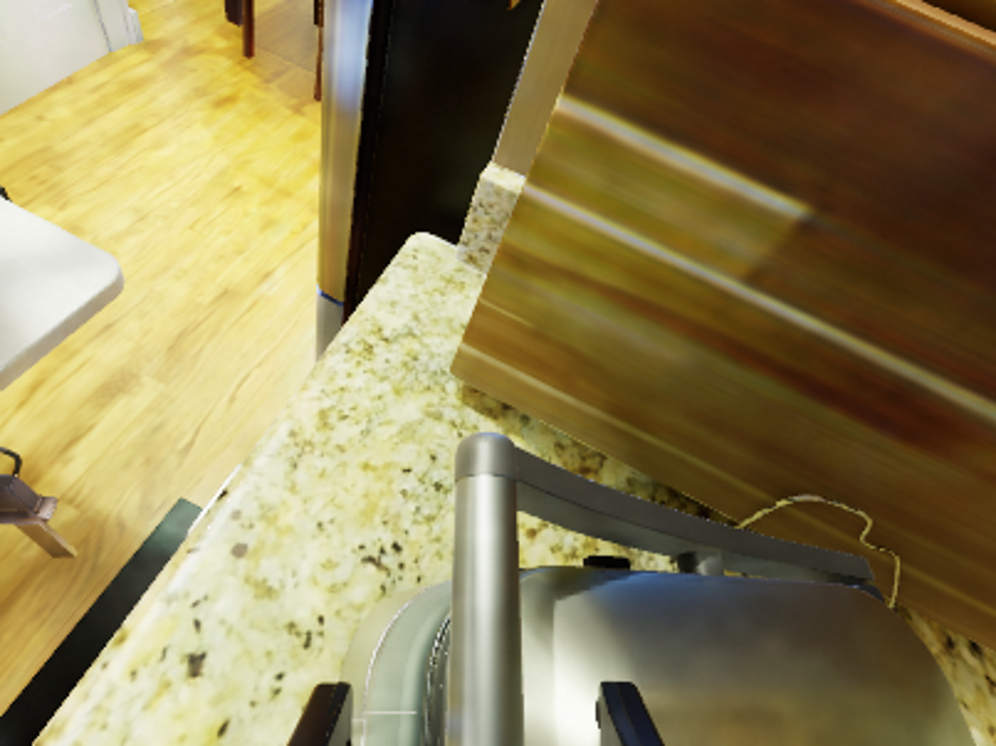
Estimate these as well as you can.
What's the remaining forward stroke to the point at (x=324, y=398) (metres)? 0.270 metres
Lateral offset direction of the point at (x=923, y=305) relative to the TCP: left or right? Right
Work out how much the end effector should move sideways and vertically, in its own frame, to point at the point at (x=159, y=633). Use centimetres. Left: 16.9 centimetres; down: 7.8 centimetres
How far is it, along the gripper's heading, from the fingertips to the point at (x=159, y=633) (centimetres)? 17.4 centimetres
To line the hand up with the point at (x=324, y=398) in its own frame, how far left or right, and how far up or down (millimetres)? Left: 110 millimetres; up: 34 millimetres
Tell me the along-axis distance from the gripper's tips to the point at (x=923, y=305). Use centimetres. 10.4 centimetres
